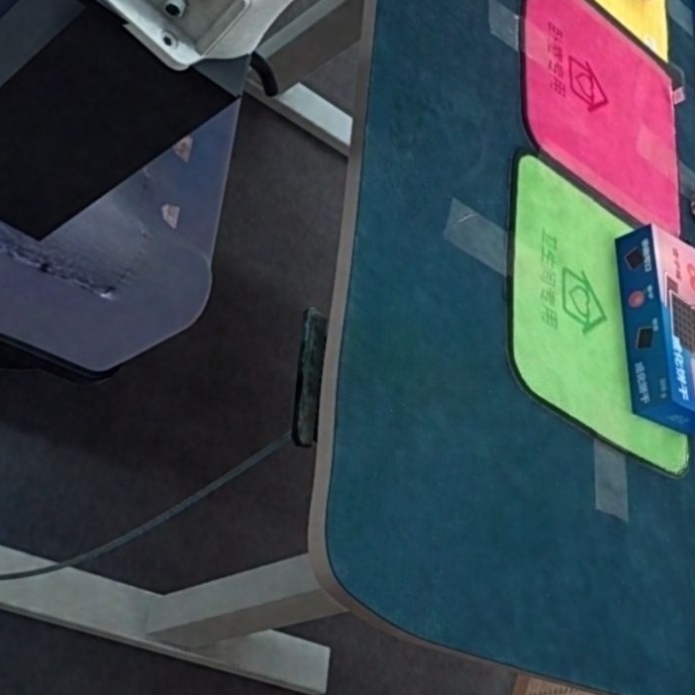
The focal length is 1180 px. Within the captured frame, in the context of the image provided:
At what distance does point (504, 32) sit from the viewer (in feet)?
4.21

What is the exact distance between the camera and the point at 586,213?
4.195 ft

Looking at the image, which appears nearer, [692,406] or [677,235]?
[692,406]

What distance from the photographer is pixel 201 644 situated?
1.63m

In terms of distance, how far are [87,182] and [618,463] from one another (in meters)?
0.58

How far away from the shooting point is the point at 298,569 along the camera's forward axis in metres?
1.41

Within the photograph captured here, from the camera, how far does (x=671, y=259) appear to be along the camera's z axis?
1.27 m

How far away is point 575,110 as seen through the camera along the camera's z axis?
1.33 metres

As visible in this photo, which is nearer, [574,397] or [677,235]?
[574,397]

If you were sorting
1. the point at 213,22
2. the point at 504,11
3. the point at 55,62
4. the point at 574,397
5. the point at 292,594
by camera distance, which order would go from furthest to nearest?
the point at 292,594
the point at 504,11
the point at 574,397
the point at 55,62
the point at 213,22

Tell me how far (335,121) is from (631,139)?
915mm

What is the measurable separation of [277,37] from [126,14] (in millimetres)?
1198

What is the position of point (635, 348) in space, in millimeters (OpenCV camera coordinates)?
(305, 2, 1235)

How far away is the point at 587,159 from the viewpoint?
1.31 meters

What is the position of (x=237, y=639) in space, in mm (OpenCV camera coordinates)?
(-158, 418, 1715)

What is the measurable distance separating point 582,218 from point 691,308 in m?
0.15

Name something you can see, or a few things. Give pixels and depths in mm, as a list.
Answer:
- pink cloth [618, 100]: 1409 mm
- green cloth [557, 228]: 1229 mm
- yellow cloth [643, 19]: 1530 mm

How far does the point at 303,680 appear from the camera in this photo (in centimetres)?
177.3
